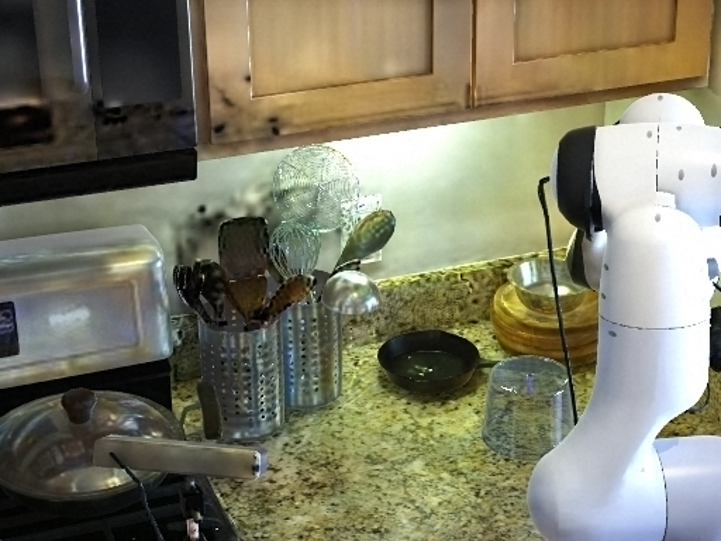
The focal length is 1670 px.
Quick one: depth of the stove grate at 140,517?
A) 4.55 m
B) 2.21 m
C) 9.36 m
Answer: B)
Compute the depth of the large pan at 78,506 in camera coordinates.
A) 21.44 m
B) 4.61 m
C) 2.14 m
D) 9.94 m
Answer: C)
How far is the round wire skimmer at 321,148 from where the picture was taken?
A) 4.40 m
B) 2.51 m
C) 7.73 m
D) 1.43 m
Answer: B)
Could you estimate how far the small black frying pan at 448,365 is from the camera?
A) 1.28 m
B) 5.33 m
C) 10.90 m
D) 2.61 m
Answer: D)
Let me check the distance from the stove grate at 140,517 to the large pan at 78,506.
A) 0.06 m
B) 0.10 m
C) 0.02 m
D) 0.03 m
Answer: B)
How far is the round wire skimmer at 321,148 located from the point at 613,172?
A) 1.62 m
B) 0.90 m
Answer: B)
